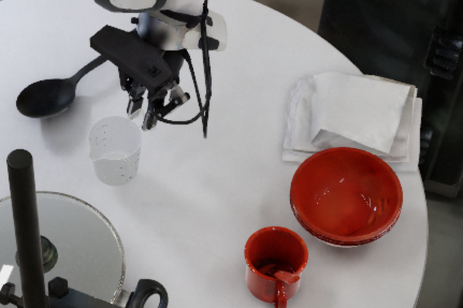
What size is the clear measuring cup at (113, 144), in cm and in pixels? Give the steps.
Real span ≈ 10.7 cm
Edge pixels: (109, 185), (117, 115)
Span in pixels = √((117 - 109)² + (185 - 115)²) = 70 px
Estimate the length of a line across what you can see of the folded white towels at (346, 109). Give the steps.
Real span ≈ 13.4 cm
Edge pixels: (313, 105), (400, 116)
Span in pixels = √((400 - 313)² + (116 - 105)²) = 88 px
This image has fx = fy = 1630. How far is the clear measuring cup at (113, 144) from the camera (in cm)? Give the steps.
Depth = focal length · real span / span in pixels = 1630 · 10.7 / 70 = 249.2 cm
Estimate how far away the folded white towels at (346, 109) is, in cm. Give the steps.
Depth = focal length · real span / span in pixels = 1630 · 13.4 / 88 = 248.2 cm
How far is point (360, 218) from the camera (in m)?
2.44
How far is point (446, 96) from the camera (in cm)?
306.9
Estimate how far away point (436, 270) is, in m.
3.23
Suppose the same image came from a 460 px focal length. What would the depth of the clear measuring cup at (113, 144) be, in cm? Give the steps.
Depth = focal length · real span / span in pixels = 460 · 10.7 / 70 = 70.3 cm
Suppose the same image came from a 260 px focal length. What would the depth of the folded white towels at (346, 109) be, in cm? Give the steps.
Depth = focal length · real span / span in pixels = 260 · 13.4 / 88 = 39.6 cm
